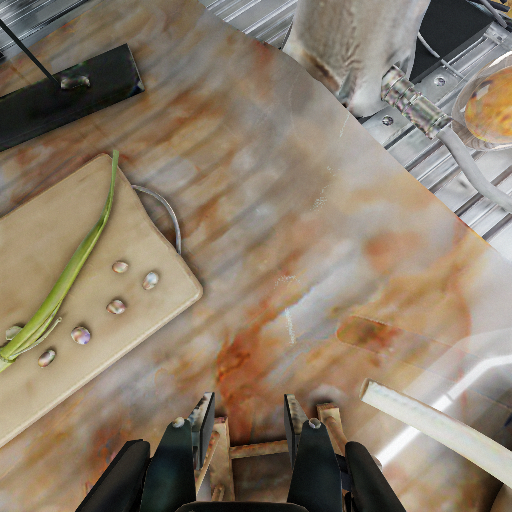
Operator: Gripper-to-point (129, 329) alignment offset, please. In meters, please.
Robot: Left by 0.133 meters, up by 0.018 meters
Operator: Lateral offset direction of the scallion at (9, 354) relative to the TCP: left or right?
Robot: Left
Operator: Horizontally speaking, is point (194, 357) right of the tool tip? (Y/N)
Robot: N
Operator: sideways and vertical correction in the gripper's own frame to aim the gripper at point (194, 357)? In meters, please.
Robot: Left by 0.064 meters, down by 0.015 meters
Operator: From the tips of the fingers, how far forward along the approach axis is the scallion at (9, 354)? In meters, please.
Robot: 0.093 meters
